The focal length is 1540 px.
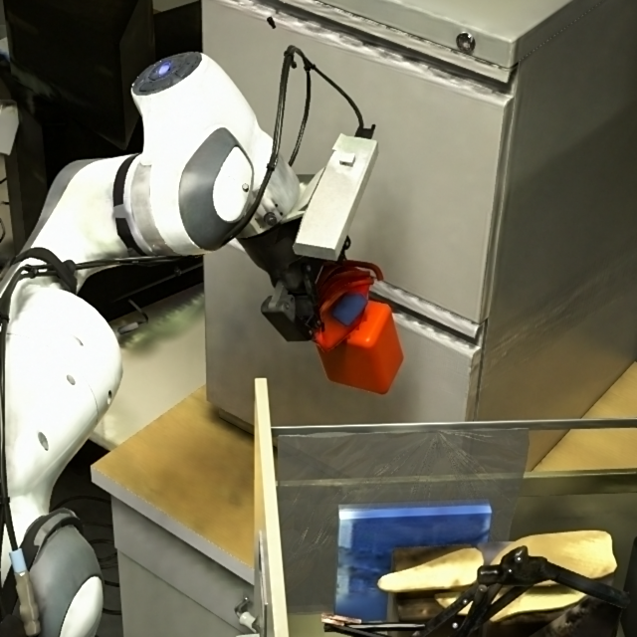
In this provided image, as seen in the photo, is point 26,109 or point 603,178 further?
point 26,109

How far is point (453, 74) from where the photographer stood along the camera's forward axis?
4.956ft

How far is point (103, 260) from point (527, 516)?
1.680ft

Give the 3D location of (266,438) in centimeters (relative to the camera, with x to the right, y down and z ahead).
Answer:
(-4.6, 10.6, 136.0)

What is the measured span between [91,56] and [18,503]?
1153mm

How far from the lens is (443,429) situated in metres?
1.452

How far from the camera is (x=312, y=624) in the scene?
1.574 metres

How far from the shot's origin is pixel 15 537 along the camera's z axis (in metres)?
1.043

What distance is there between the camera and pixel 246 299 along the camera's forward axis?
72.43 inches

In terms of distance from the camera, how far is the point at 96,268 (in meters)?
1.368

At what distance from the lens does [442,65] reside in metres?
1.514

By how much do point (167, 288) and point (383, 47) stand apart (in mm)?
1064

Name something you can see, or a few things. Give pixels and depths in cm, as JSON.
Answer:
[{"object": "black tripod", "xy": [538, 570], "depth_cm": 134.9}]

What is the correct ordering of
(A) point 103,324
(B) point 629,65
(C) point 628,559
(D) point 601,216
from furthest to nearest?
(D) point 601,216, (B) point 629,65, (C) point 628,559, (A) point 103,324

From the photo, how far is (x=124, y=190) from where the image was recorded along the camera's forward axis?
4.331 ft

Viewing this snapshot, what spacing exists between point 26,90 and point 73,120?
114mm

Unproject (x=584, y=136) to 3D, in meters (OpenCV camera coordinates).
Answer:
(0.289, -0.197, 1.672)

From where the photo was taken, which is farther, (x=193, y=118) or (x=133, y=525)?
(x=133, y=525)
